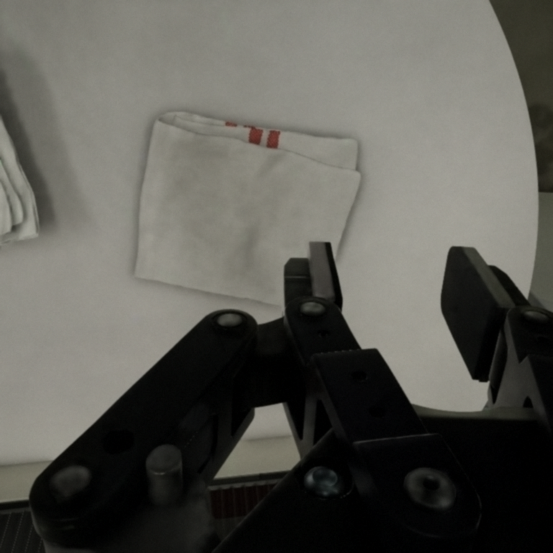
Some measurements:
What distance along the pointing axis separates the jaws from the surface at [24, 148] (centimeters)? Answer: 27.9
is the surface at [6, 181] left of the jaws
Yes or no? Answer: yes
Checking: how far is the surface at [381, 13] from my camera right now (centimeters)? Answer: 41.7
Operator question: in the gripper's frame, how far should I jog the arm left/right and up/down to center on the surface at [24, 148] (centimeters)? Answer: left: 22.1, down: 3.3
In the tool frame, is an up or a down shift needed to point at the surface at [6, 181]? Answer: down
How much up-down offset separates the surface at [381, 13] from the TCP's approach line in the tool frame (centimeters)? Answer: up: 6.0
